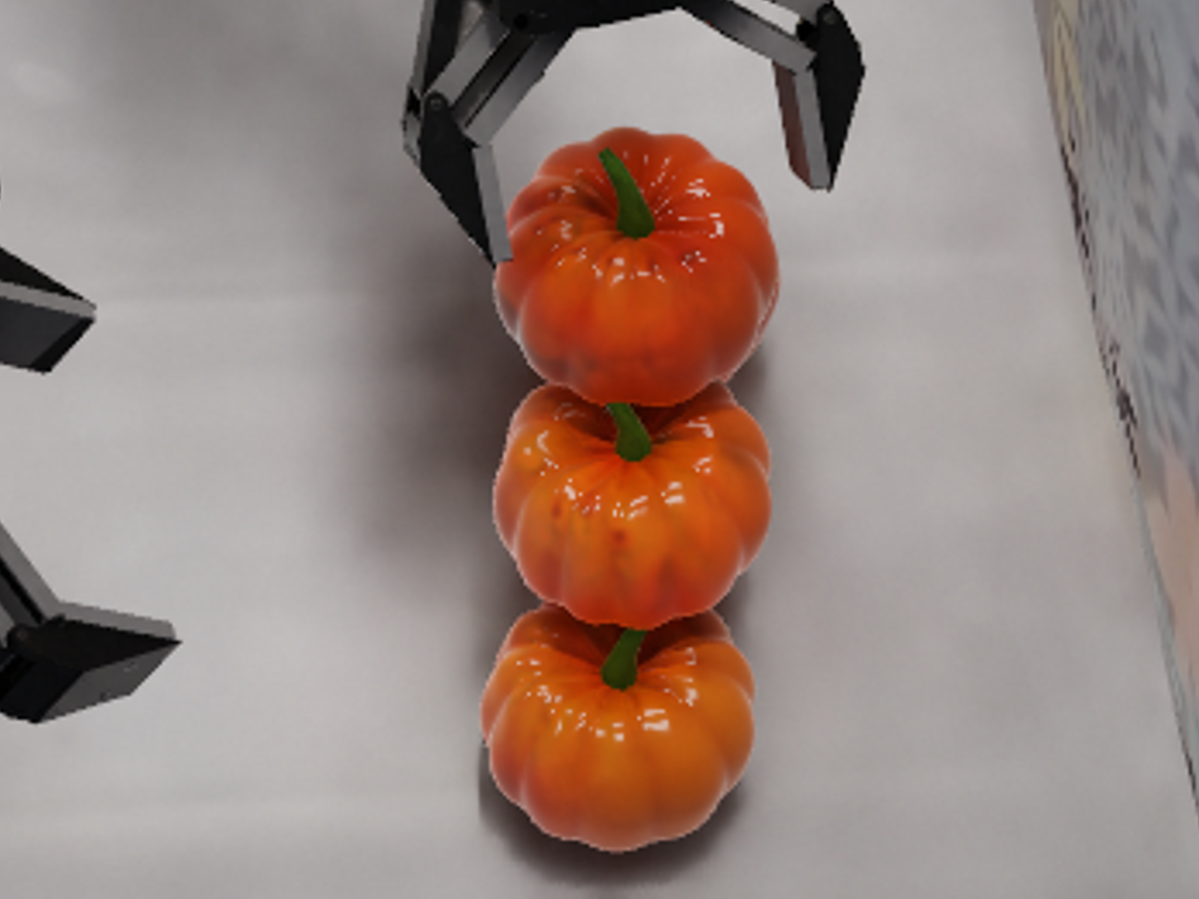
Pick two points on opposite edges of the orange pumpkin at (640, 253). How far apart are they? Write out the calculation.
True span ≈ 8.4 cm
Opposite edges: (612, 402), (663, 134)
Span in pixels = sqrt((663 - 612)^2 + (402 - 134)^2) = 273 px
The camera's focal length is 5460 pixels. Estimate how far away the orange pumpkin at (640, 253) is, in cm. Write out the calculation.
Depth = focal length * true span / span in pixels = 5460 * 8.4 / 273 = 168.0 cm
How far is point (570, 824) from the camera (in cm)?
170.2
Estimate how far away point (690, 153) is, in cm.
166.6
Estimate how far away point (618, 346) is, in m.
1.642
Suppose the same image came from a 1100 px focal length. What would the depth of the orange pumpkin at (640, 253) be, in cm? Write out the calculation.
Depth = focal length * true span / span in pixels = 1100 * 8.4 / 273 = 33.8 cm
